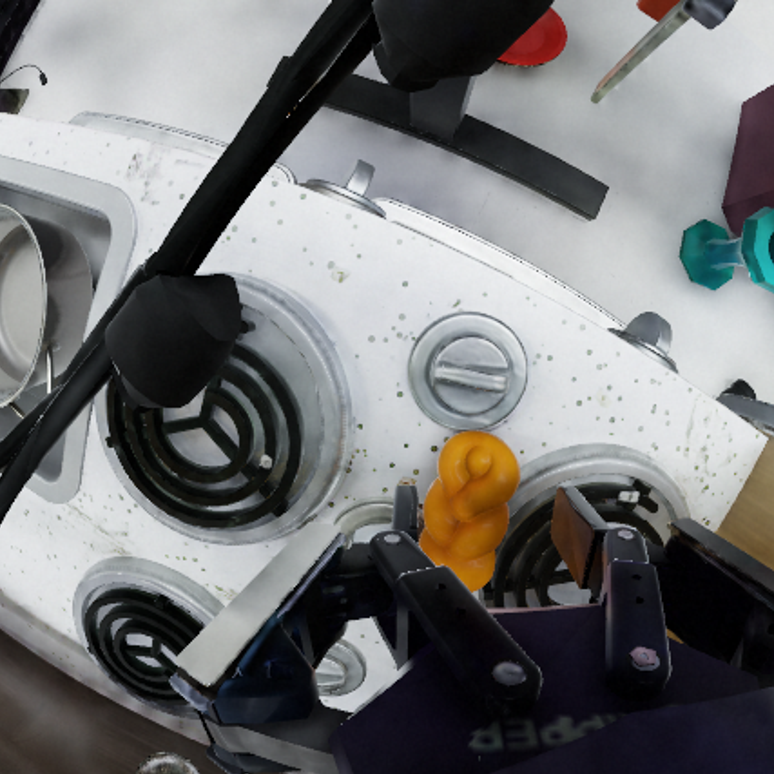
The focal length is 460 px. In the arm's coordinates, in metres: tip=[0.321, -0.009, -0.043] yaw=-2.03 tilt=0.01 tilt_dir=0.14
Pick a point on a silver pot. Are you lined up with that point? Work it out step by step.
Silver pot: pixel (15, 312)
Where the gripper would land: (477, 480)
Gap right in the picture ≈ -0.327 m
Gap up in the picture ≈ 0.078 m
Picture right, in the arm's axes = (cos(yaw), sin(yaw)) = (cos(-2.03), sin(-2.03)) = (-0.443, -0.896)
Picture up, in the arm's axes = (-sin(yaw), cos(yaw)) = (0.896, -0.443)
Move = gap right × picture right + gap up × picture up = -0.327 × (-0.443, -0.896) + 0.078 × (0.896, -0.443) = (0.215, 0.258) m
Target = tip + move = (0.321, -0.009) + (0.215, 0.258) = (0.536, 0.249) m
Distance to move = √(0.215² + 0.258²) = 0.336 m
Lined up (within 0.02 m)? 0.336 ≥ 0.02, so no
